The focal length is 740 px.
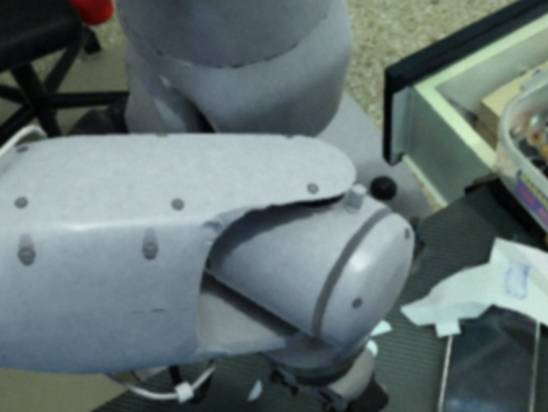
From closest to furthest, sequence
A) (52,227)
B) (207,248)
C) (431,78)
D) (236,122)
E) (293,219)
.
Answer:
(52,227)
(207,248)
(293,219)
(236,122)
(431,78)

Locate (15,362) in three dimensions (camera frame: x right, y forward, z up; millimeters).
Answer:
(-114, 331, -69)

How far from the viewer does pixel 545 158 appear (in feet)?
2.228

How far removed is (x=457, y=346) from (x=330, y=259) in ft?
1.086

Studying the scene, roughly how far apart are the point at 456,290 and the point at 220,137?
0.365 metres

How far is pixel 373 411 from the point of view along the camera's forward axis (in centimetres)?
50.1

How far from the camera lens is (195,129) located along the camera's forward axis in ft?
2.701

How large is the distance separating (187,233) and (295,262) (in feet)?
0.187

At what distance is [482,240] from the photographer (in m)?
0.690

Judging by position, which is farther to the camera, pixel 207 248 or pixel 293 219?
pixel 293 219

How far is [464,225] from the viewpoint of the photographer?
2.301 ft

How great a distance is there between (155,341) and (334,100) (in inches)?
21.04

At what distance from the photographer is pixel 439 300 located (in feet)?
2.128

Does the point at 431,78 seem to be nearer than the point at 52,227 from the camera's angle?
No

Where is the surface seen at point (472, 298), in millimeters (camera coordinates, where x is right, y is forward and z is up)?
(172, 635, -81)

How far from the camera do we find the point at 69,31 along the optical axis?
142.7cm

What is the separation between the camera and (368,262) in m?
0.333
